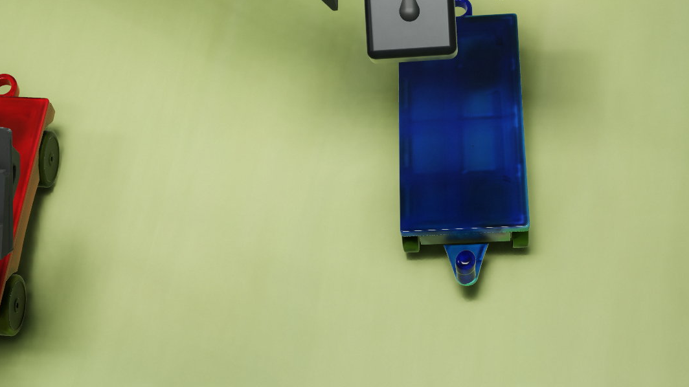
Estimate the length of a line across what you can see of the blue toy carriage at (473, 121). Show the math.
Physical size ≈ 7.4 cm
Edge pixels: (398, 125), (523, 120)
Apparent size = sqrt((523 - 398)^2 + (125 - 120)^2) = 125 px
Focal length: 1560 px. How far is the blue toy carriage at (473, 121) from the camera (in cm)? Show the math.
Depth = focal length * physical size / apparent size = 1560 * 7.4 / 125 = 92.4 cm
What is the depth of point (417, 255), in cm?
93.5
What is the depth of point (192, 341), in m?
0.923
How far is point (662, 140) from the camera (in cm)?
95.7
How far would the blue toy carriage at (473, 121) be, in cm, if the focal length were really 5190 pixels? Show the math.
Depth = focal length * physical size / apparent size = 5190 * 7.4 / 125 = 307.2 cm
